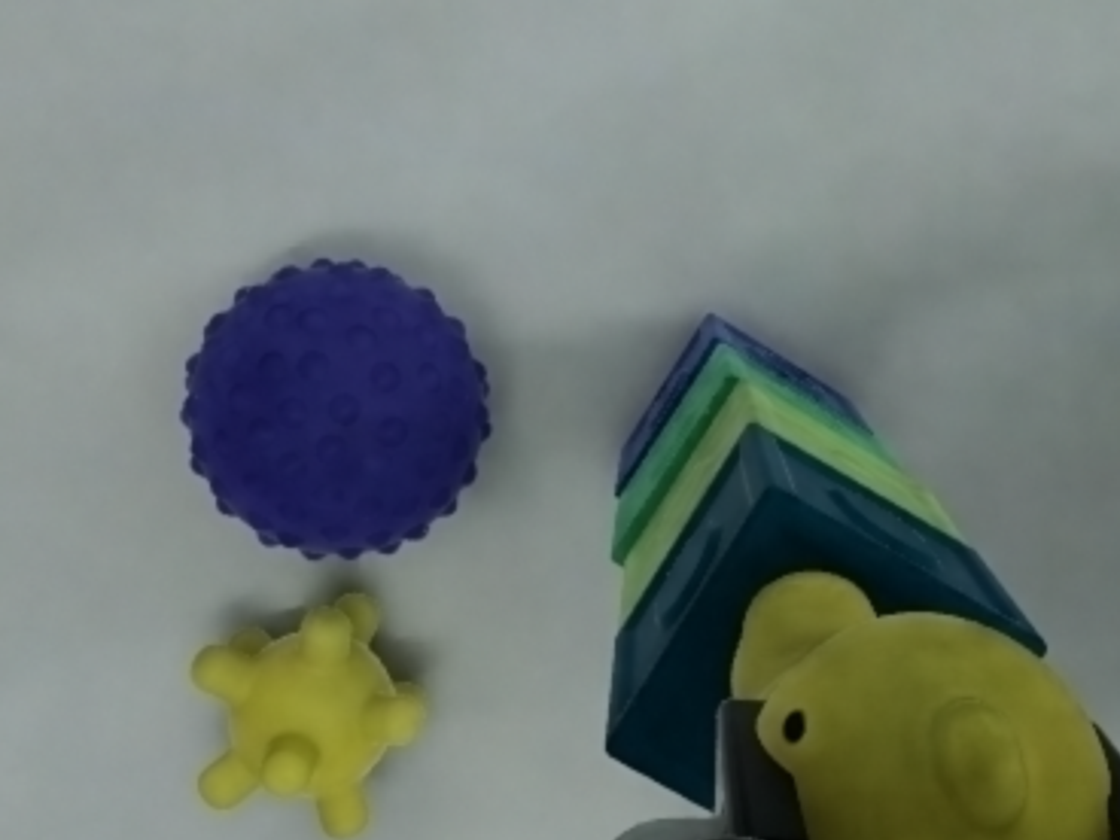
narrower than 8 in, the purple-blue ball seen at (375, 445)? Yes
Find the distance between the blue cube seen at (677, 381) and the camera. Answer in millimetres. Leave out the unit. 391
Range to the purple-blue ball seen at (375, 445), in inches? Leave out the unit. 13.8
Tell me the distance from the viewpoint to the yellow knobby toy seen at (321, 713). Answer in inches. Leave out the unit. 15.7
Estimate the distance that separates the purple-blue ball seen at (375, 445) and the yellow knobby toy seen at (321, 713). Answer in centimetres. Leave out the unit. 9.6
